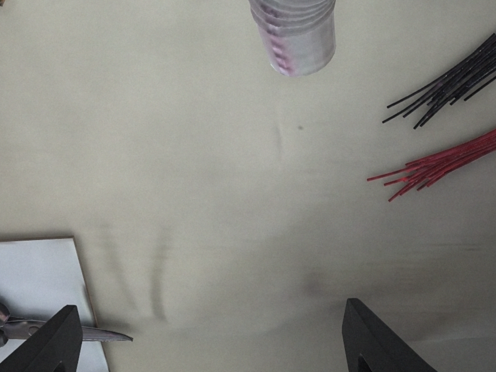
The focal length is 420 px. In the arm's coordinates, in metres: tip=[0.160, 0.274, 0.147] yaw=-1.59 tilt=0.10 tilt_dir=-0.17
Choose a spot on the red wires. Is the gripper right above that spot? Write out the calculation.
Red wires: pixel (469, 152)
Spot straight below the gripper: (213, 167)
Offset right in the image ~ 0.132 m
Offset up in the image ~ 0.010 m
Image right, in the arm's axes = (cos(yaw), sin(yaw)) = (cos(-1.59), sin(-1.59)) = (-0.019, -1.000)
Image up, in the arm's axes = (-sin(yaw), cos(yaw)) = (1.000, -0.019)
Move = offset right * image right + offset up * image up = 0.132 * (-0.019, -1.000) + 0.010 * (1.000, -0.019) = (0.007, -0.132) m
Target = tip + move = (0.160, 0.274) + (0.007, -0.132) = (0.167, 0.142) m
Distance to move = sqrt(0.007**2 + (-0.132)**2) = 0.132 m
Lined up (within 0.02 m)? 0.132 >= 0.02, so no
